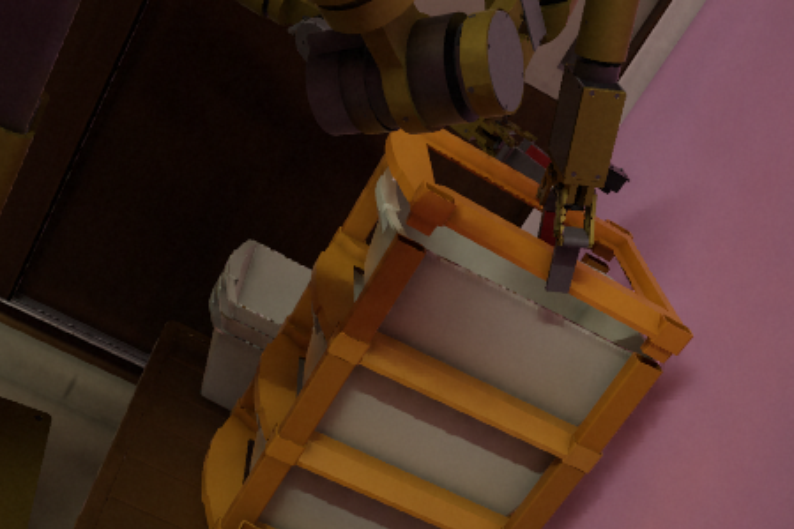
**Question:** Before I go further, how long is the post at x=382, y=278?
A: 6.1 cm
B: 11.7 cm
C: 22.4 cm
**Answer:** B

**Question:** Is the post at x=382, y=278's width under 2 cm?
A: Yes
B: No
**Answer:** B

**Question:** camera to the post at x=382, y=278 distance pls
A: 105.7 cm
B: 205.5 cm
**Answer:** A

